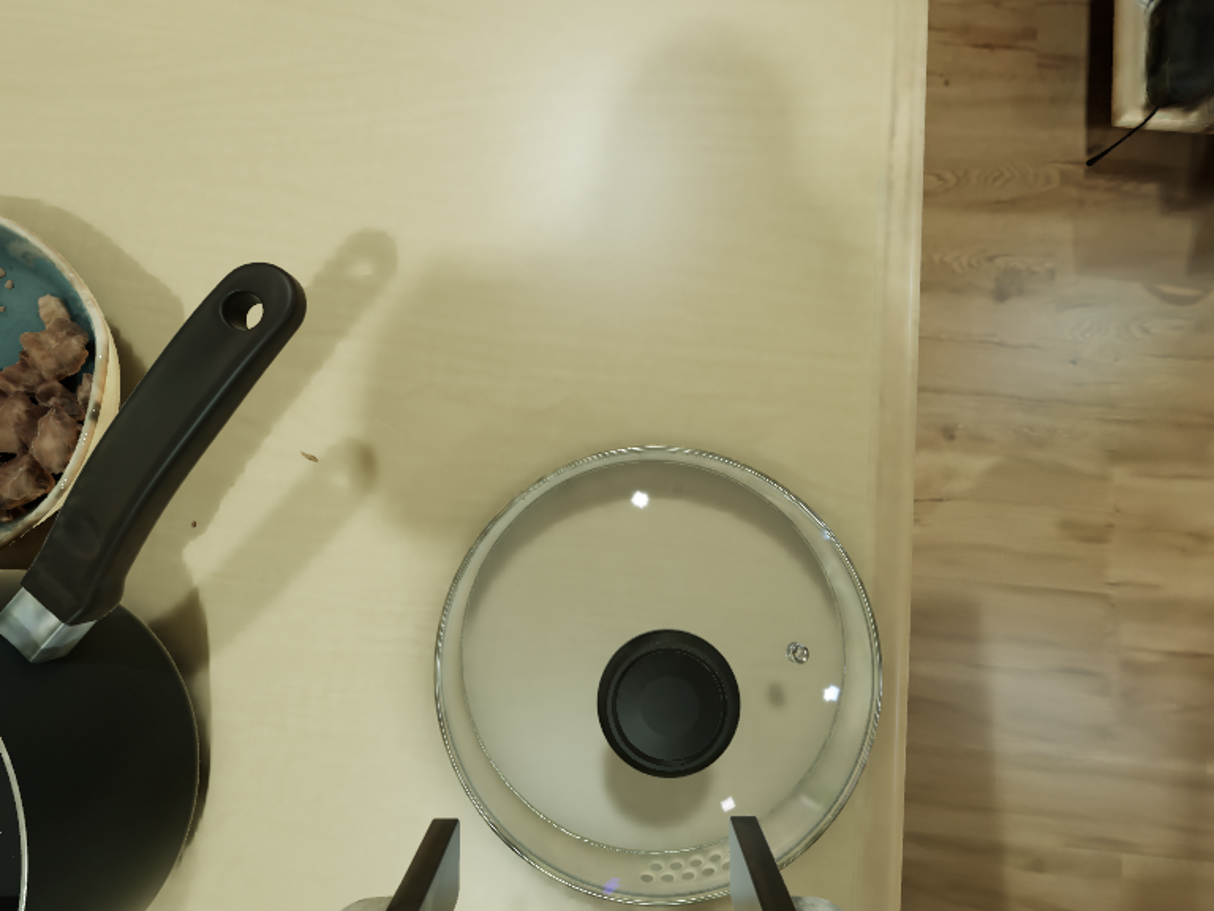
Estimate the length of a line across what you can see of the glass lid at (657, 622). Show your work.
Actual size ≈ 20.4 cm
Endpoints: (657, 444), (657, 906)
Size in pixels = 906 − 444 = 462 px
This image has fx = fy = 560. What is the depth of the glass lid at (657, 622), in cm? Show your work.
Depth = focal length × actual size / size in pixels = 560 × 20.4 / 462 = 24.7 cm
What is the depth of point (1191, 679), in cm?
102.9
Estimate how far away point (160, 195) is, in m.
0.315
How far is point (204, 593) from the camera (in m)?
0.296
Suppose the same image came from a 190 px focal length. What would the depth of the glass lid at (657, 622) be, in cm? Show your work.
Depth = focal length × actual size / size in pixels = 190 × 20.4 / 462 = 8.4 cm
